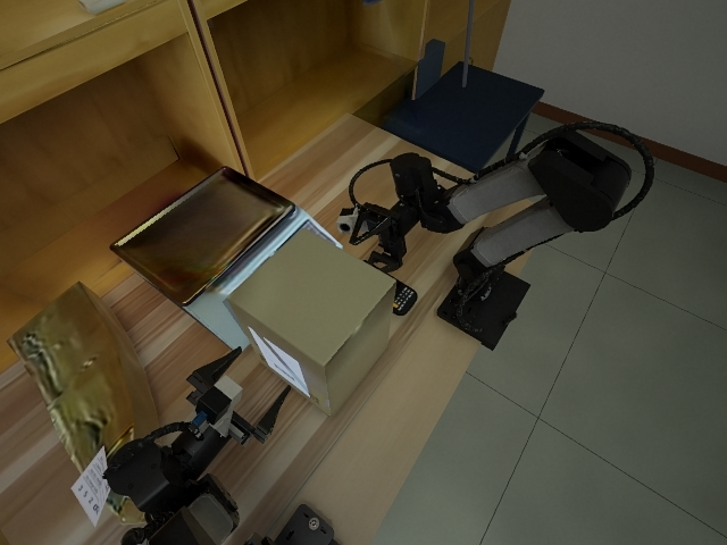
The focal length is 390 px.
[request] Compute the depth of the long gold parcel located at (78,365) in camera coordinates. (in millimeters)
[reply] 670 millimeters.
[request] in the picture how much farther away the spot at (257,250) is than the spot at (349,369)
(in millimeters)
[reply] 175 millimeters.
[request] How far from the spot at (227,390) is the long gold parcel located at (78,365) in millimeters?
[reply] 381 millimeters.
[request] In the actual world, the cardboard box located at (329,329) is how far from the spot at (257,250) in millimeters?
[reply] 338 millimeters.
[request] Estimate the camera's range to the spot at (48,366). (in millimeters)
[reply] 671 millimeters.
